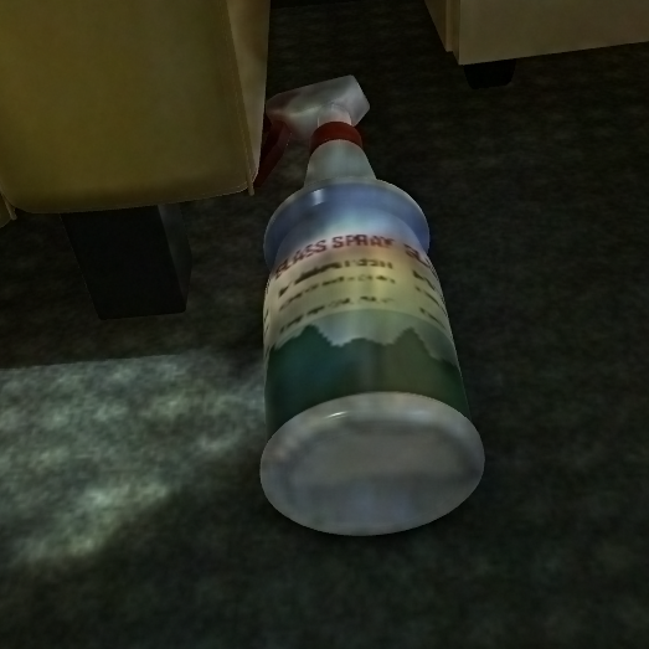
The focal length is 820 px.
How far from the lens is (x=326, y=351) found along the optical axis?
31.2 cm

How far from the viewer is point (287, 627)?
12.36 inches

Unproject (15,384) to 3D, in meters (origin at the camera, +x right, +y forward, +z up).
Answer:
(-0.161, 0.423, -0.031)

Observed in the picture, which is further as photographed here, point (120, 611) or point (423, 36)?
point (423, 36)

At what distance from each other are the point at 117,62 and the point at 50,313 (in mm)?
216

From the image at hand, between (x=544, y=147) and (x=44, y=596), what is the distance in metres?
0.40

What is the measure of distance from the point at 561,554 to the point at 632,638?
4.0cm

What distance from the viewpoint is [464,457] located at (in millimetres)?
303

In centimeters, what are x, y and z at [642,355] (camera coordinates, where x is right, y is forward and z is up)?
(15.4, 40.0, -1.5)

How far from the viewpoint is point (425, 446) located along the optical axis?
0.30 m

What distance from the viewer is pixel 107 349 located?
43.6 cm

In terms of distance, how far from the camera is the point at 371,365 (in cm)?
30.3

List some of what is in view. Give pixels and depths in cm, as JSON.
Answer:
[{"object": "spray bottle", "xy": [360, 390], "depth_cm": 29.4}]

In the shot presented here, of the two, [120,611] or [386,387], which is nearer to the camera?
[386,387]

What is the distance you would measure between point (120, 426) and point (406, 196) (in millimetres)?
178

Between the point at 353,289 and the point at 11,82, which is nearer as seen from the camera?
the point at 11,82

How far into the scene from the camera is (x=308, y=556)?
335mm

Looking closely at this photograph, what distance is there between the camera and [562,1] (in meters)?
0.44
